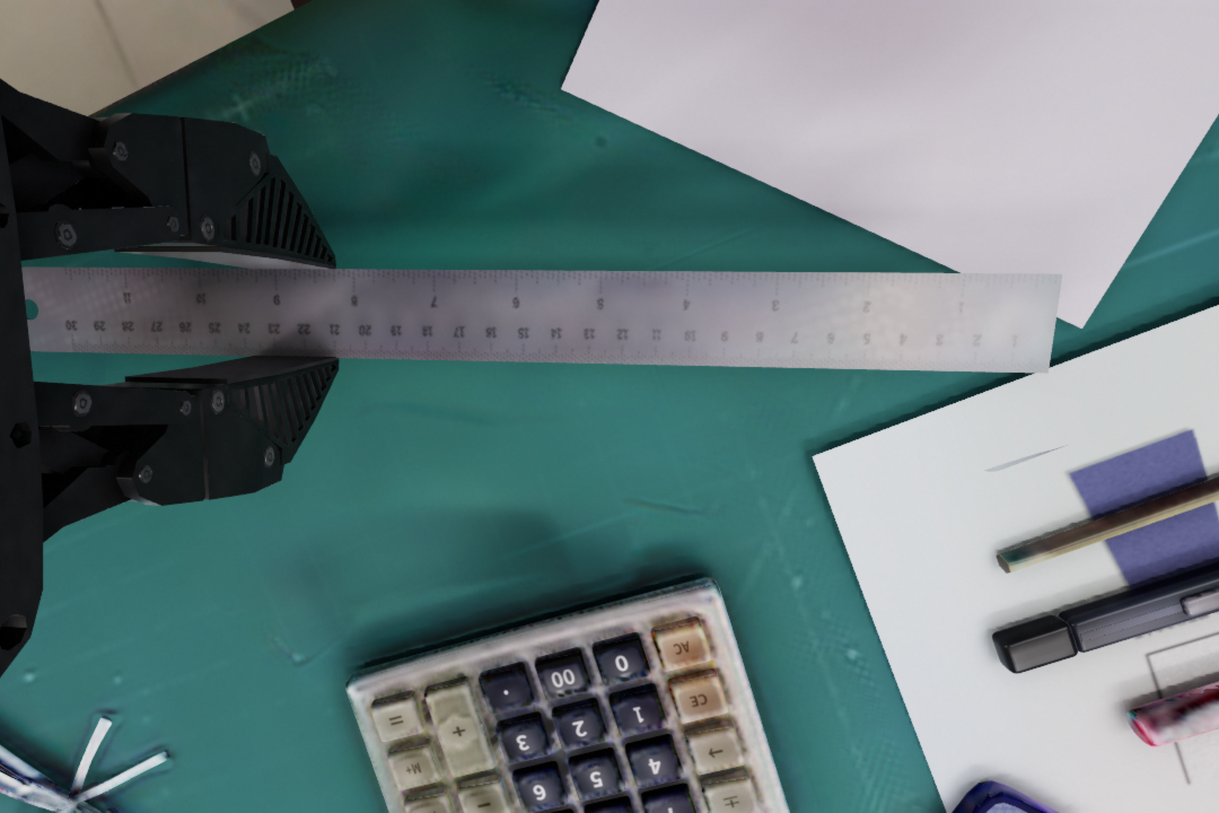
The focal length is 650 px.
- wondering how long the metal ruler at (106, 303) is
Give it in inches. Return JSON.
- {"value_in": 12}
- would the metal ruler at (106, 303) be more than 2.4 inches across
Return JSON.
- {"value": false}
- In three-dimensional space, how far apart are the white strips at (89, 754) and the metal ruler at (106, 303), in inches? Return JSON.
- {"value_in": 9}
- I want to know how far the small red screwdriver is from the camera. Give it in inches. Return JSON.
- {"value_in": 9}
- How far back from the lens is the metal ruler at (106, 303), in inches? Return JSON.
- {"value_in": 8}
- Could you estimate how far the pencil is from the camera, in inches? Return JSON.
- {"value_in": 9}
